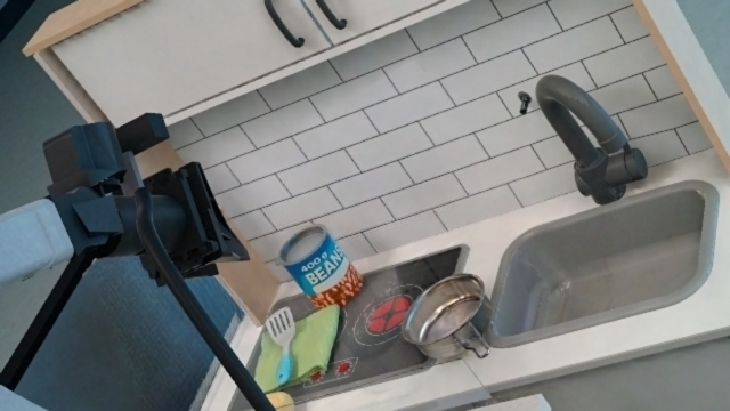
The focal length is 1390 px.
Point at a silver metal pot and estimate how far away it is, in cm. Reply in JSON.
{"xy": [451, 316], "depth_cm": 144.9}
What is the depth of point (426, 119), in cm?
150.1
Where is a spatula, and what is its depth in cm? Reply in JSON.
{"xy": [282, 368], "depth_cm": 151.8}
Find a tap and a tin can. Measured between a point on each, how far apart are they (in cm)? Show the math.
Tap: pixel (633, 162), depth ≈ 141.6 cm
Tin can: pixel (321, 272), depth ≈ 156.4 cm
Gap across the image ≈ 34.3 cm
Depth gap = 156.4 - 141.6 = 14.8 cm
Distance = √(gap across the image² + depth gap²) = √(34.3² + 14.8²) = 37.4 cm
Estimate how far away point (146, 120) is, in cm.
132.4
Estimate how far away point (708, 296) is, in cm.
125.5
